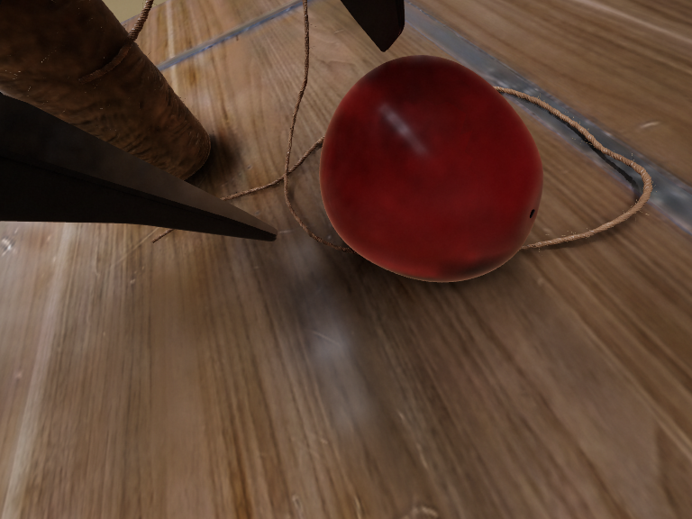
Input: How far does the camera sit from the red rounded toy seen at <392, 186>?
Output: 6.5 centimeters.
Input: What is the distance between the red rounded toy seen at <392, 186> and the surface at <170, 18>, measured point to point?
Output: 49.6 centimeters.
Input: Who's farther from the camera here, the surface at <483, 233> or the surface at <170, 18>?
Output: The surface at <170, 18>.
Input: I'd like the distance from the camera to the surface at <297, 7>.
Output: 25.3 centimeters.
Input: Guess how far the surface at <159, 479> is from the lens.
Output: 9.8 centimeters.
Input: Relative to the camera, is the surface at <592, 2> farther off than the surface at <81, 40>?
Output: Yes.
